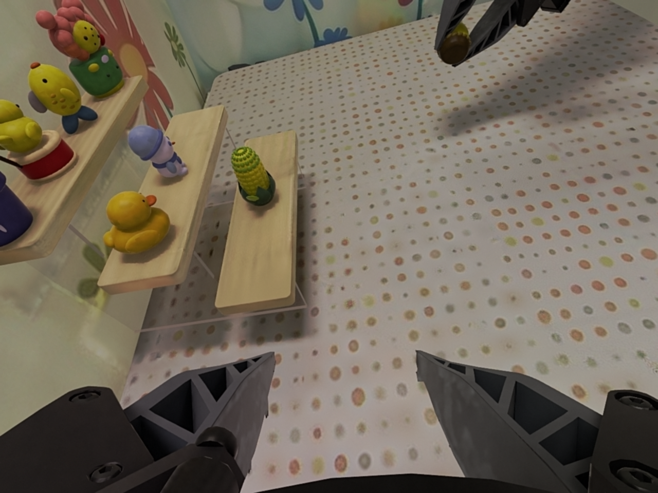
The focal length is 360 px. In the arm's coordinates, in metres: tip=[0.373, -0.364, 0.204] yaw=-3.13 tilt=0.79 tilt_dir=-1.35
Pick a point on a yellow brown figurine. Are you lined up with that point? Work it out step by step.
Yellow brown figurine: pixel (458, 42)
Going straight down, the gripper lands at: (380, 449)
Gap right in the picture ≈ 0.105 m
Gap up in the picture ≈ 0.296 m
Picture right, in the arm's axes = (cos(yaw), sin(yaw)) = (cos(-3.13), sin(-3.13)) = (-1.000, -0.012)
Picture up, in the arm's axes = (-sin(yaw), cos(yaw)) = (0.012, -1.000)
Move = gap right · picture right + gap up · picture up = 0.105 · (-1.000, -0.012) + 0.296 · (0.012, -1.000) = (-0.101, -0.297) m
Target = tip + move = (0.373, -0.364) + (-0.101, -0.297) = (0.272, -0.661) m
Length of the move = √((-0.101)² + (-0.297)²) = 0.314 m
Lined up (within 0.02 m)? 0.314 ≥ 0.02, so no
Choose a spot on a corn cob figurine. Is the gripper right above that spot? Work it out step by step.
Corn cob figurine: pixel (260, 189)
Going straight down, the gripper lands at: (380, 449)
Gap right in the picture ≈ -0.070 m
Gap up in the picture ≈ 0.169 m
Picture right, in the arm's axes = (cos(yaw), sin(yaw)) = (cos(-3.13), sin(-3.13)) = (-1.000, -0.012)
Picture up, in the arm's axes = (-sin(yaw), cos(yaw)) = (0.012, -1.000)
Move = gap right · picture right + gap up · picture up = -0.070 · (-1.000, -0.012) + 0.169 · (0.012, -1.000) = (0.072, -0.168) m
Target = tip + move = (0.373, -0.364) + (0.072, -0.168) = (0.445, -0.532) m
Length of the move = √(0.072² + (-0.168)²) = 0.183 m
Lined up (within 0.02 m)? 0.183 ≥ 0.02, so no
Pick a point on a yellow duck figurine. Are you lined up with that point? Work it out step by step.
Yellow duck figurine: pixel (146, 224)
Going straight down, the gripper lands at: (380, 449)
Gap right in the picture ≈ -0.121 m
Gap up in the picture ≈ 0.103 m
Picture right, in the arm's axes = (cos(yaw), sin(yaw)) = (cos(-3.13), sin(-3.13)) = (-1.000, -0.012)
Picture up, in the arm's axes = (-sin(yaw), cos(yaw)) = (0.012, -1.000)
Move = gap right · picture right + gap up · picture up = -0.121 · (-1.000, -0.012) + 0.103 · (0.012, -1.000) = (0.122, -0.102) m
Target = tip + move = (0.373, -0.364) + (0.122, -0.102) = (0.495, -0.466) m
Length of the move = √(0.122² + (-0.102)²) = 0.159 m
Lined up (within 0.02 m)? 0.159 ≥ 0.02, so no
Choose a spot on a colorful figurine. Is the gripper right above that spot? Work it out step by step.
Colorful figurine: pixel (73, 39)
Going straight down, the gripper lands at: (380, 449)
Gap right in the picture ≈ -0.189 m
Gap up in the picture ≈ 0.245 m
Picture right, in the arm's axes = (cos(yaw), sin(yaw)) = (cos(-3.13), sin(-3.13)) = (-1.000, -0.012)
Picture up, in the arm's axes = (-sin(yaw), cos(yaw)) = (0.012, -1.000)
Move = gap right · picture right + gap up · picture up = -0.189 · (-1.000, -0.012) + 0.245 · (0.012, -1.000) = (0.192, -0.243) m
Target = tip + move = (0.373, -0.364) + (0.192, -0.243) = (0.565, -0.607) m
Length of the move = √(0.192² + (-0.243)²) = 0.310 m
Lined up (within 0.02 m)? 0.310 ≥ 0.02, so no
